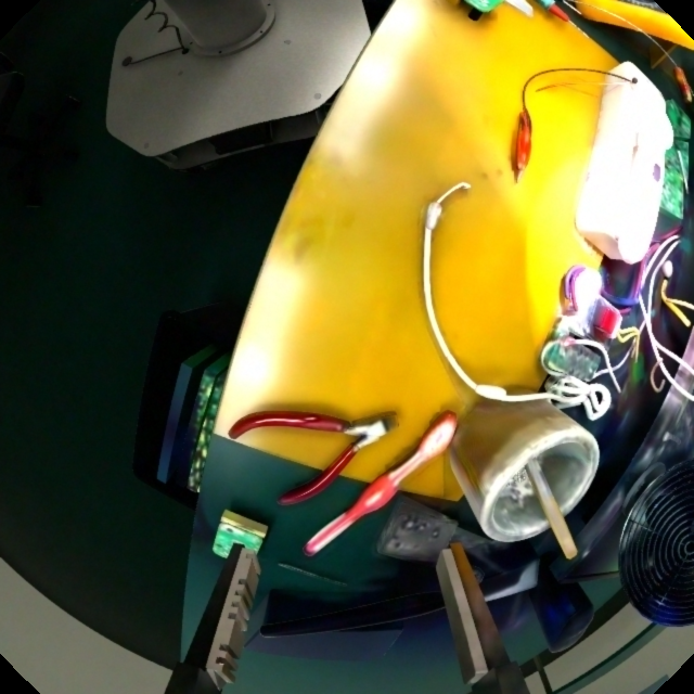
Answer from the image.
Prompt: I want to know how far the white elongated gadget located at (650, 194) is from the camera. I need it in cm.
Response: It's about 13 cm away.

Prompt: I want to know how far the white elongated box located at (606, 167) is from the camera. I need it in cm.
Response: It's about 15 cm away.

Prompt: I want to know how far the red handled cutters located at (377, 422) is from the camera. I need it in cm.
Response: It's about 22 cm away.

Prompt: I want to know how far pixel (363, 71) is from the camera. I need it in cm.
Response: It's about 17 cm away.

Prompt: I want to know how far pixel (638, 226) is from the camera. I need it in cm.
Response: It's about 14 cm away.

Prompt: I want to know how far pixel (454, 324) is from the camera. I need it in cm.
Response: It's about 21 cm away.

